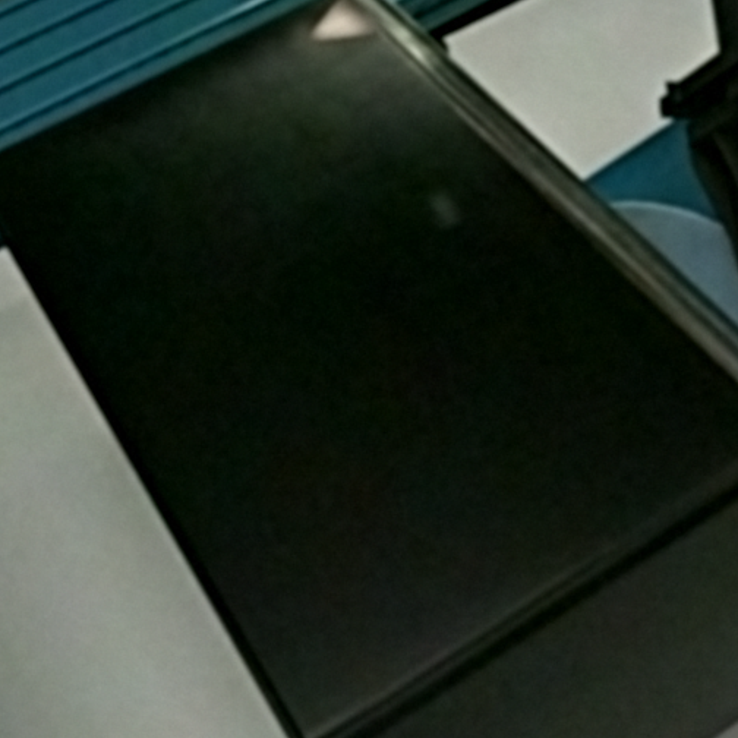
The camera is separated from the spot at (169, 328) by 61 cm.
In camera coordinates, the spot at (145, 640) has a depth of 77 cm.
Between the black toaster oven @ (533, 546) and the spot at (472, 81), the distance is 25 cm.
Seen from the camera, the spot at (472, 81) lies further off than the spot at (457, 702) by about 17 cm.
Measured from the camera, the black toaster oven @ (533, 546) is 51 cm away.
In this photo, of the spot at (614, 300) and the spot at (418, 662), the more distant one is the spot at (614, 300).
